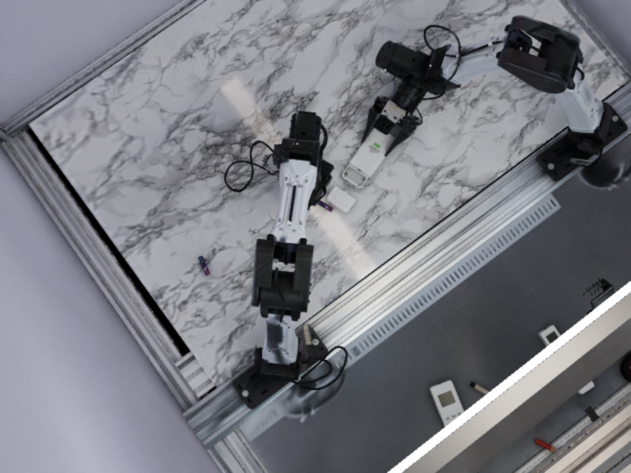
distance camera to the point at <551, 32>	1.28 meters
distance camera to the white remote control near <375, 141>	1.62 meters
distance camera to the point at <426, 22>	1.68 meters
